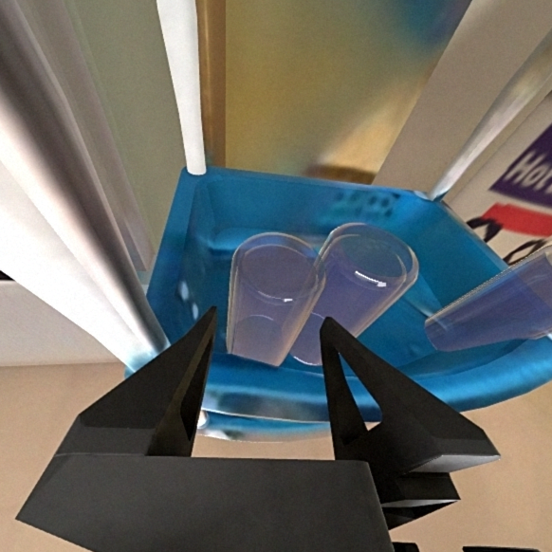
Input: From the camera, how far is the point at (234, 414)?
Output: 4.7 in
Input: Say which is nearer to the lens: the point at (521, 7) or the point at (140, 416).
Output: The point at (140, 416)
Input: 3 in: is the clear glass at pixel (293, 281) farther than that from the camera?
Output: Yep
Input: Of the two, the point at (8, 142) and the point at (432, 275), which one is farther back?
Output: The point at (432, 275)
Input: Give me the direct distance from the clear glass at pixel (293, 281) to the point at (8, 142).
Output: 4.3 in
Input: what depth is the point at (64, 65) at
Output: 5.9 in
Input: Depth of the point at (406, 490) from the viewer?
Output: 2.3 in
